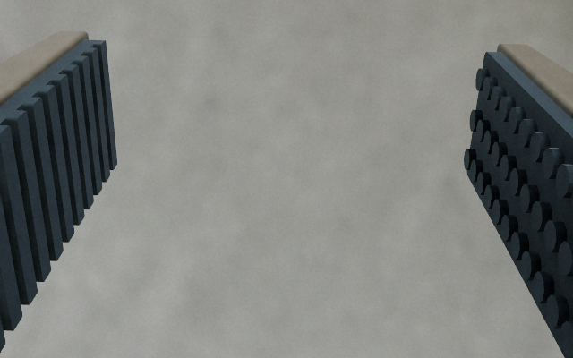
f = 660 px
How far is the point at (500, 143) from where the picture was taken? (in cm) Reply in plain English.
The point at (500, 143) has a depth from the camera of 8.2 centimeters.
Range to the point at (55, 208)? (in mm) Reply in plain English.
From the viewpoint of this photo, the point at (55, 208) is 75 millimeters away.
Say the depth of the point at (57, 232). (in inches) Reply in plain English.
The point at (57, 232) lies at roughly 3.0 inches from the camera.
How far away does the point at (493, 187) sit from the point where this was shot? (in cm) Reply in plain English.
Measured from the camera, the point at (493, 187) is 8.4 centimeters away.
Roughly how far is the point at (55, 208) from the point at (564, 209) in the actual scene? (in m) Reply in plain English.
Straight-line distance, the point at (55, 208) to the point at (564, 209): 0.054 meters.
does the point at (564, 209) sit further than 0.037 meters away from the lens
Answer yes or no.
yes
